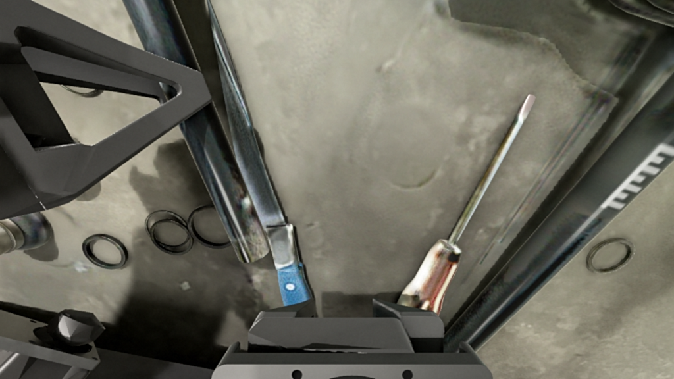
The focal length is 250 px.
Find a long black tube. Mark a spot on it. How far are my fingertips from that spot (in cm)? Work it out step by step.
Where the fingertips would meet: pixel (344, 306), depth ≈ 19.2 cm
Long black tube: pixel (241, 209), depth ≈ 14.6 cm
Ahead = object depth - fingertip depth = 14.6 - 19.2 = -4.6 cm
Right of the fingertips ≈ -6.2 cm
Down from the fingertips ≈ -8.0 cm
Straight-line distance = √(ahead² + right² + down²) = √((-4.6)² + (-6.2)² + (-8.0)²) = 11.1 cm
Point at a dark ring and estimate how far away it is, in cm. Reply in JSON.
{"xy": [90, 258], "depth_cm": 22.3}
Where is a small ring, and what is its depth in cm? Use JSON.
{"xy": [589, 256], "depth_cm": 22.2}
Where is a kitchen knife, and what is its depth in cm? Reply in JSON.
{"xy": [249, 166], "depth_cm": 19.0}
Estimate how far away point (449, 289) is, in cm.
24.1
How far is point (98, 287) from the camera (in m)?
0.243
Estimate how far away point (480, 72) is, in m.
0.167
